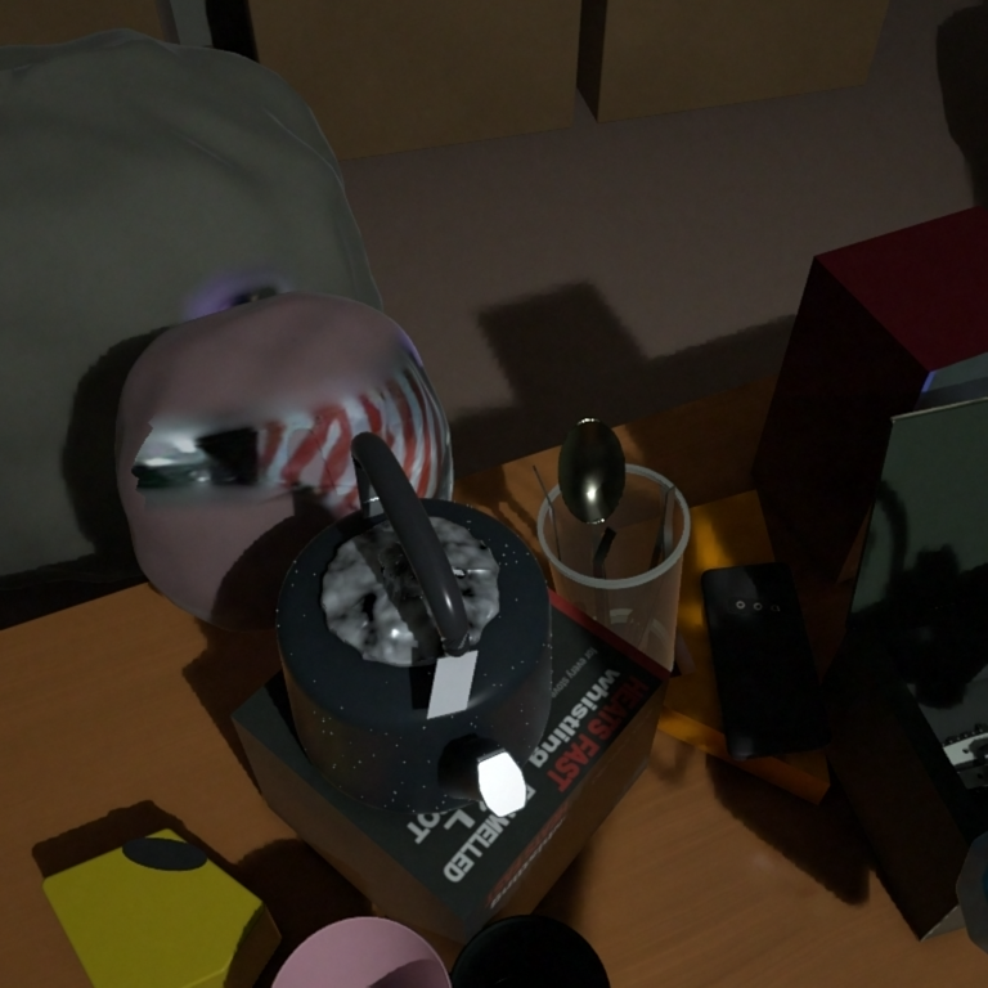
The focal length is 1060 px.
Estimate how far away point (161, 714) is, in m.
0.799
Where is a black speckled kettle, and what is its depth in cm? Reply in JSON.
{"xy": [467, 697], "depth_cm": 51.3}
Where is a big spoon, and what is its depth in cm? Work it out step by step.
Position in the image: (589, 481)
Opposite edges: (559, 488), (623, 488)
Size in the image = 623 − 559 = 64 px
Actual size ≈ 4.4 cm
Depth = focal length × actual size ÷ size in the image = 1060 × 4.4 ÷ 64 = 72.9 cm
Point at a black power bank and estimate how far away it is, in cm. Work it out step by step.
Position in the image: (773, 627)
Opposite edges: (714, 667), (811, 651)
Size in the image = √((811 − 714)² + (667 − 651)²) = 98 px
Actual size ≈ 7.4 cm
Depth = focal length × actual size ÷ size in the image = 1060 × 7.4 ÷ 98 = 80.0 cm
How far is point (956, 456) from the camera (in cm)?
62.9
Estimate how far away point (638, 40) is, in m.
2.041
